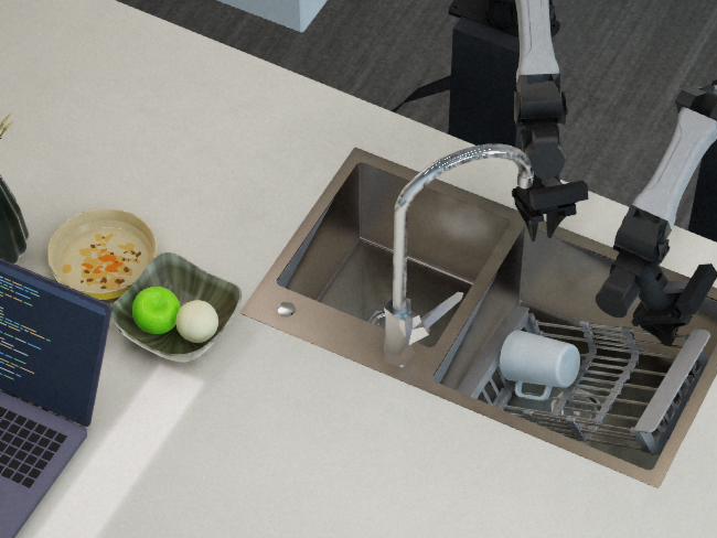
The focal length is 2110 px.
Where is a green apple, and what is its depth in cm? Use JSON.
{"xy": [156, 315], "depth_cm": 339.1}
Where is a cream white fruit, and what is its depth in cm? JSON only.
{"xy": [198, 312], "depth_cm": 338.0}
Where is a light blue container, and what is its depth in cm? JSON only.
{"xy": [523, 356], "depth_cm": 356.1}
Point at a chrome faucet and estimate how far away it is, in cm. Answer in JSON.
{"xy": [398, 343], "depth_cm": 337.0}
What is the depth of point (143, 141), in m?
3.701
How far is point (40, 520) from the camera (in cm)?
323.0
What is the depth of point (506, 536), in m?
3.232
